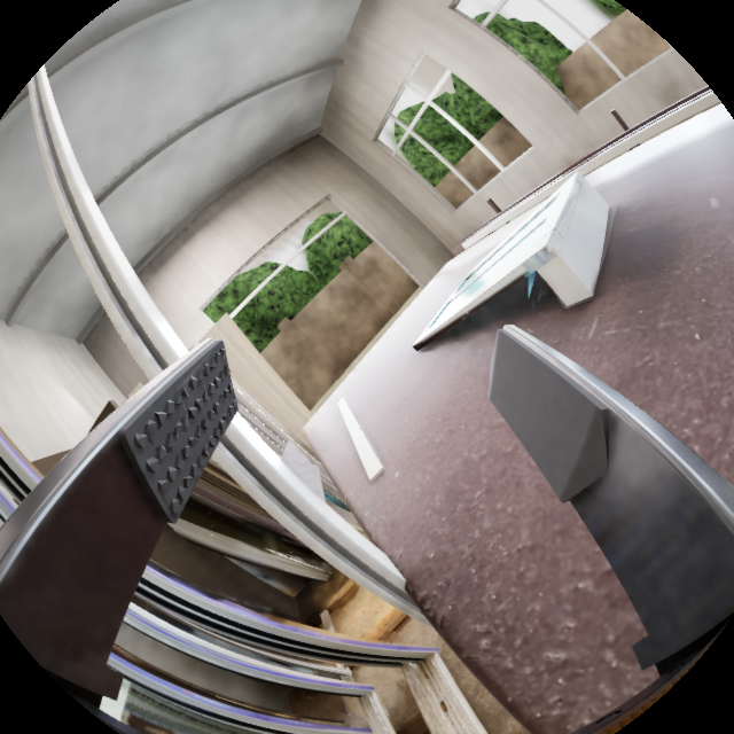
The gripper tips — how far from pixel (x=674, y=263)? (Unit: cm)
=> 39
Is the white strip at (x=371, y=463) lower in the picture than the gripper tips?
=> yes
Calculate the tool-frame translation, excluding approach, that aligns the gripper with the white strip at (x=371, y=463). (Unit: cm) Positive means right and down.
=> [2, 31]
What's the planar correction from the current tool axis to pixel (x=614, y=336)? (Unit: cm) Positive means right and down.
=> [27, 3]
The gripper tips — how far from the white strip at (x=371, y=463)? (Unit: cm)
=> 43
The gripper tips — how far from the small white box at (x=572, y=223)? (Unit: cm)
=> 45
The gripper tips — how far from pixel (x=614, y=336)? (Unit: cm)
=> 31
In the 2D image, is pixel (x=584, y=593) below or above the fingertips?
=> below
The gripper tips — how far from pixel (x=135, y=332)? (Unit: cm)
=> 22
